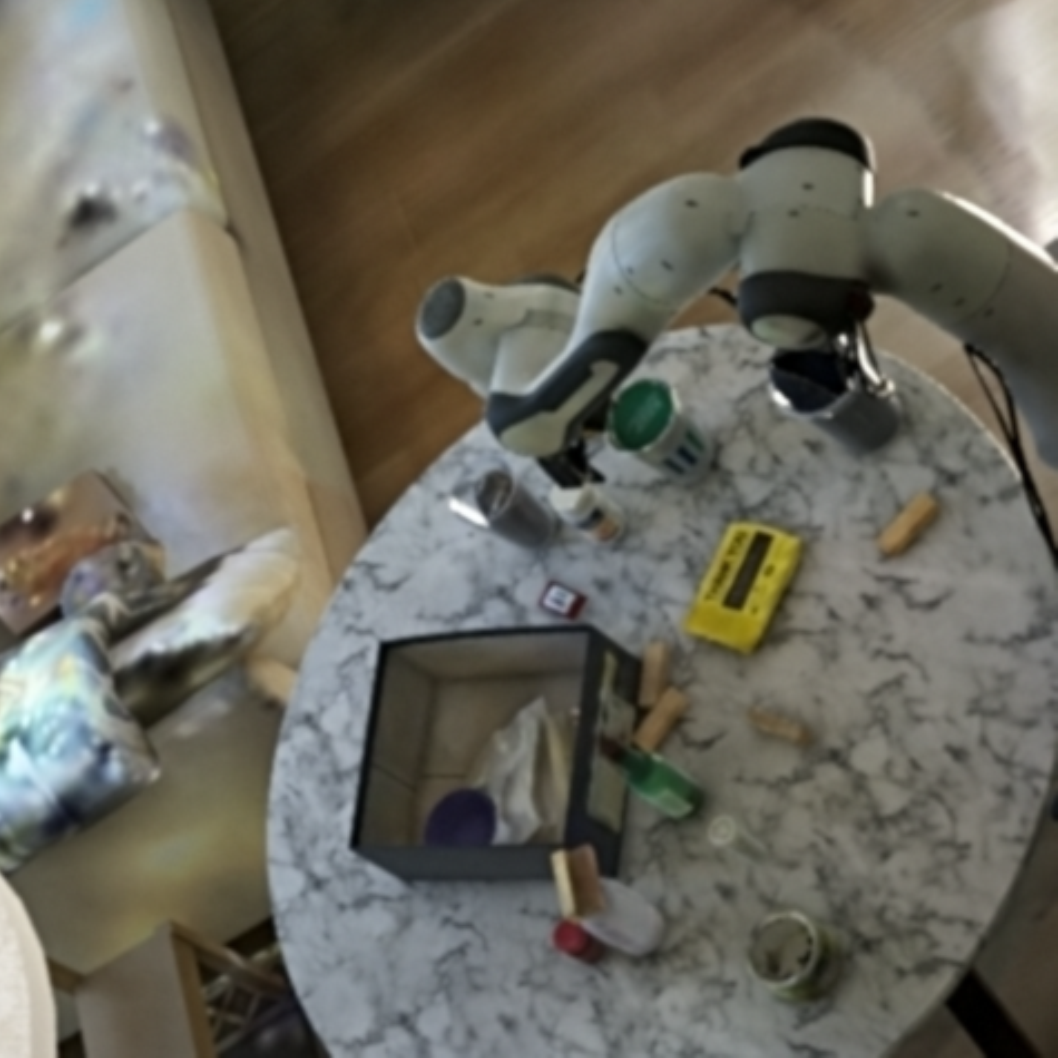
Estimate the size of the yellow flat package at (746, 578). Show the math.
Physical size ≈ 14.3 cm
Edges: (716, 641), (770, 530)
Size in the image = sqrt((770 - 716)^2 + (641 - 530)^2) = 123 px
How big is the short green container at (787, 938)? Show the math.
Physical size ≈ 10.4 cm
Edges: (753, 926), (835, 986)
Size in the image = sqrt((835 - 753)^2 + (986 - 926)^2) = 102 px
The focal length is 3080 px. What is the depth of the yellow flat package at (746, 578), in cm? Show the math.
Depth = focal length * physical size / size in the image = 3080 * 14.3 / 123 = 358.1 cm
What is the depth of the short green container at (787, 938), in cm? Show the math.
Depth = focal length * physical size / size in the image = 3080 * 10.4 / 102 = 314.0 cm
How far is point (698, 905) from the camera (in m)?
3.344
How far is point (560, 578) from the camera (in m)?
3.648
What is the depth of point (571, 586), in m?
3.633
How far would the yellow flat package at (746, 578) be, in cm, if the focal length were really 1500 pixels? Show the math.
Depth = focal length * physical size / size in the image = 1500 * 14.3 / 123 = 174.4 cm
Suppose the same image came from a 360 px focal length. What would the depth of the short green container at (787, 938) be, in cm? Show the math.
Depth = focal length * physical size / size in the image = 360 * 10.4 / 102 = 36.7 cm
